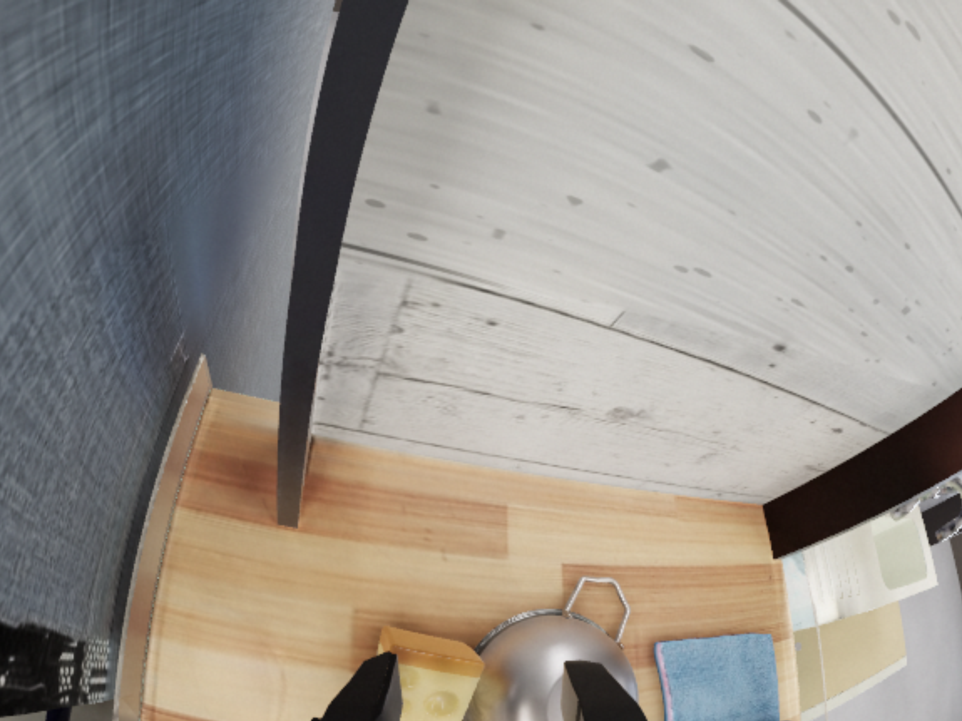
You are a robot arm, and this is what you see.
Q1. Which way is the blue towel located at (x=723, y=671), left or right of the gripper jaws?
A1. right

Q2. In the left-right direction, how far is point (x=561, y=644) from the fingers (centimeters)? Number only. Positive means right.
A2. +3.2

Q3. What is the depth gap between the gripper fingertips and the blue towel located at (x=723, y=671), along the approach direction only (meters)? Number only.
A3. 0.082

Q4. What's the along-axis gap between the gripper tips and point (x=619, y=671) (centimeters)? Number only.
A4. 4.5

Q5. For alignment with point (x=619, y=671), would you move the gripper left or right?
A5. right

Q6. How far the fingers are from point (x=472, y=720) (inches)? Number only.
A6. 2.1

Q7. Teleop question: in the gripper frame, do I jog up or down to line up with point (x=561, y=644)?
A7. down

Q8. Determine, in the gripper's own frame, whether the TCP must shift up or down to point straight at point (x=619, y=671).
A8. down

